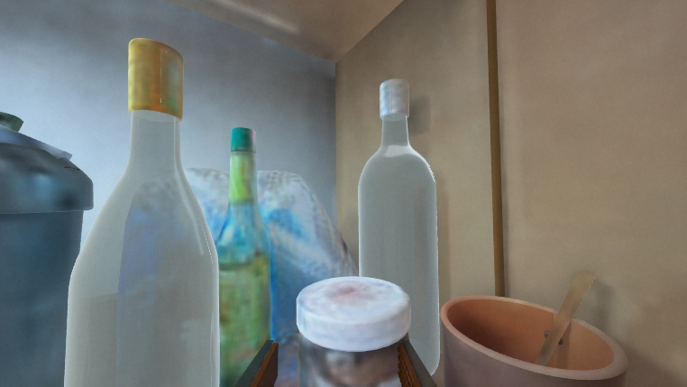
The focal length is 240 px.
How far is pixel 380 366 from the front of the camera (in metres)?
0.14

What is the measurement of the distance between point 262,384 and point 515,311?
197mm

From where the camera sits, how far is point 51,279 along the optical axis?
0.13m

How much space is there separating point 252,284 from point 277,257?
50 mm

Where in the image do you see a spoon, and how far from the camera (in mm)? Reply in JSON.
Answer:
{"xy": [566, 316], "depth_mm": 167}

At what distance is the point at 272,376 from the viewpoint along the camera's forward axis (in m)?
0.13

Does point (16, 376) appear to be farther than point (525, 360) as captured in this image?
No

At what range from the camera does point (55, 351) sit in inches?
5.27

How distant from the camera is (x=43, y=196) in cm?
12.2

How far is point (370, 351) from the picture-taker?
138mm

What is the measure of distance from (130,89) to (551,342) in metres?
0.32

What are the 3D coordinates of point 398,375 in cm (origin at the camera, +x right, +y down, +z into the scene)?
(3.2, 11.1, 14.3)

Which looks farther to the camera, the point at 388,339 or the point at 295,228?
the point at 295,228

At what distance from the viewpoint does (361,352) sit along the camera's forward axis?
137 mm

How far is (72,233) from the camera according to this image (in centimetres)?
14.2

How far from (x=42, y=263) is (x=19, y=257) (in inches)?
0.42

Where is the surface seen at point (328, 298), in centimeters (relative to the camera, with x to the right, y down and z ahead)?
(-1.2, 7.5, 16.7)

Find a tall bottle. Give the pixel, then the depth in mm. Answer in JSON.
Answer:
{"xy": [154, 335], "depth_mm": 123}

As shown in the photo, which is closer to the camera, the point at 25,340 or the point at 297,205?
the point at 25,340
